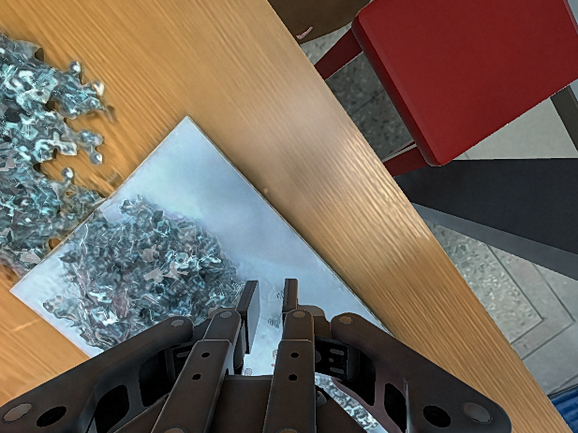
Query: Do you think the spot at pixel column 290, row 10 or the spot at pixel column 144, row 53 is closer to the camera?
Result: The spot at pixel column 144, row 53
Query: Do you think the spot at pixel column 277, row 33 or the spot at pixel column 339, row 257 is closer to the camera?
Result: The spot at pixel column 277, row 33
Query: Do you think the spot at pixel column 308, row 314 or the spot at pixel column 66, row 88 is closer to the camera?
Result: The spot at pixel column 308, row 314
